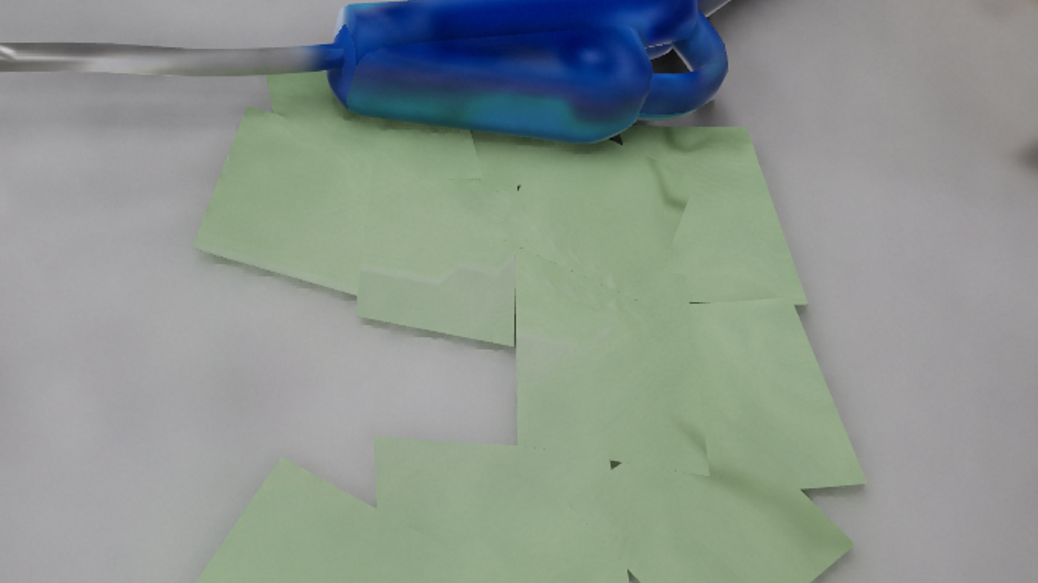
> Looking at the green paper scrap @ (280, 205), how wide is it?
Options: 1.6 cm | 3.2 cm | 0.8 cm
3.2 cm
